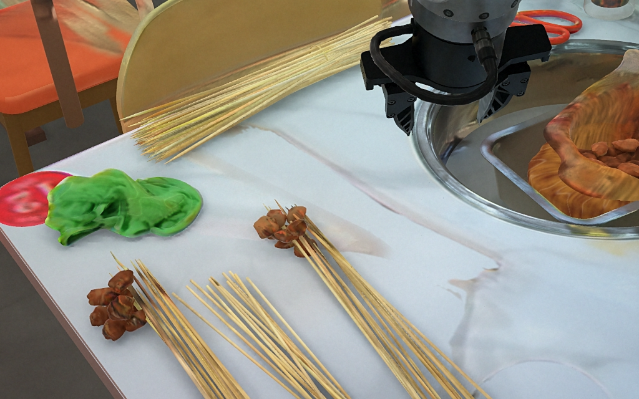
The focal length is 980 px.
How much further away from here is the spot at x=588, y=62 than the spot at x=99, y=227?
approx. 23.5 cm
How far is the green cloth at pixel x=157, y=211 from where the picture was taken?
approx. 100.2 cm
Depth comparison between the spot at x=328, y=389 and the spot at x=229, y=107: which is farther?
the spot at x=229, y=107
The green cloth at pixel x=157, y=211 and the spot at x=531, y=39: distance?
approx. 43.8 cm
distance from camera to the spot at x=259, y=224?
approx. 95.9 cm
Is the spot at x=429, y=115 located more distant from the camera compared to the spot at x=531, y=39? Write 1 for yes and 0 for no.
1
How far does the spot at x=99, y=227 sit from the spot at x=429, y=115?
approx. 40.0 cm
